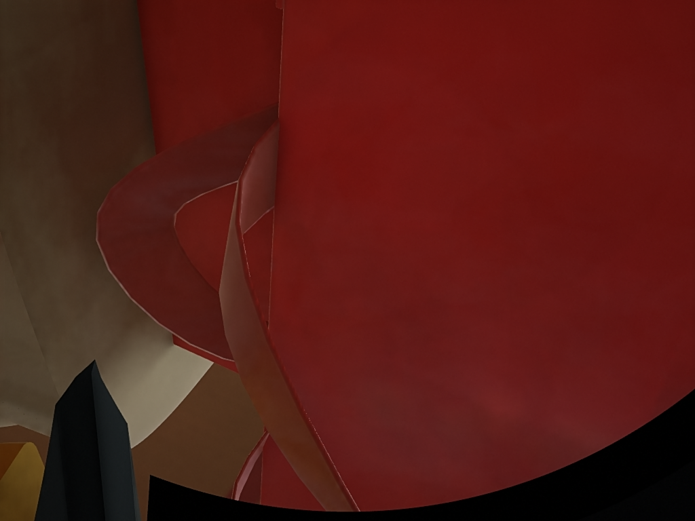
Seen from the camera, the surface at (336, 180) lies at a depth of 9.7 cm.
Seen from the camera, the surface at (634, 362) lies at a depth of 9.3 cm.
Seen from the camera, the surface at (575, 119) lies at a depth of 7.9 cm.
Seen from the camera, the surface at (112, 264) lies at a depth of 15.0 cm.
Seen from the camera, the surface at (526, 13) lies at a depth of 7.5 cm.
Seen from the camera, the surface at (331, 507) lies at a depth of 8.2 cm.
